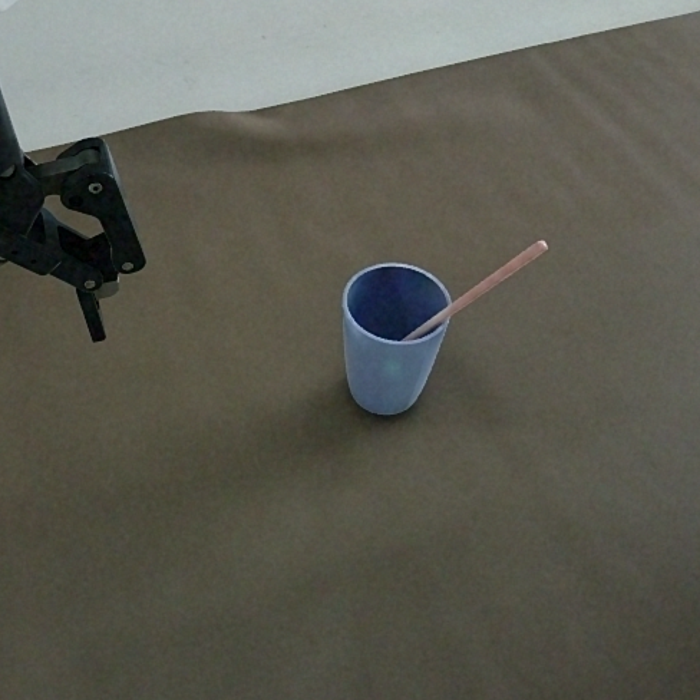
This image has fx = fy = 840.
**Question:** What's the distance from my viewpoint to the pink chopstick at (475, 291)?
**Answer:** 21.8 in.

**Question:** Find out if the blue cup at (395, 314) is farther than 50 in from the camera
**Answer:** No.

**Question:** Work out how far the spot at pixel (439, 336) is from the camera's viewpoint.
**Answer:** 23.3 in.

